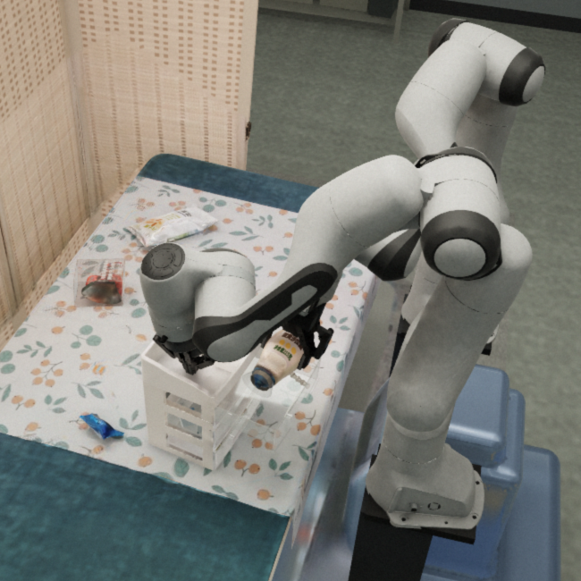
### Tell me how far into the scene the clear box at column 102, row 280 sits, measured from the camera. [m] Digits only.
1.96

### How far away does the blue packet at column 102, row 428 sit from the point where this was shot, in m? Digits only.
1.70

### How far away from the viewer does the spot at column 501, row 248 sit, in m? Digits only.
1.22

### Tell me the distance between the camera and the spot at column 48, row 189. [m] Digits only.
2.40

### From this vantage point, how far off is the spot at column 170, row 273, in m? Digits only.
1.31

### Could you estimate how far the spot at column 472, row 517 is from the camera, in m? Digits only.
1.61

